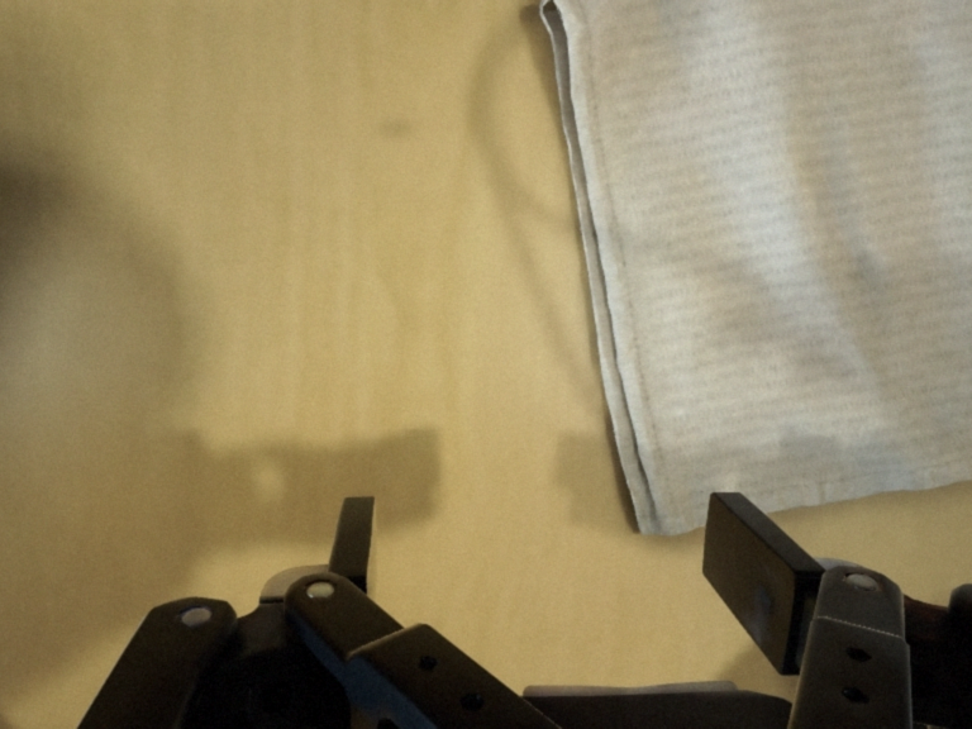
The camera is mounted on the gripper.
The spot at pixel x=81, y=672 lies to the gripper's left.
To bring the fingertips to the spot at pixel x=166, y=124, the gripper must move 11.9 cm left, 10.3 cm up and 11.7 cm forward.
Counting only the direction the gripper points, the spot at pixel x=81, y=672 is ahead of the jaw tips by 8.0 cm.
The up/down offset of the spot at pixel x=81, y=672 from the tool axis, in the gripper's frame, is 10.0 cm down.
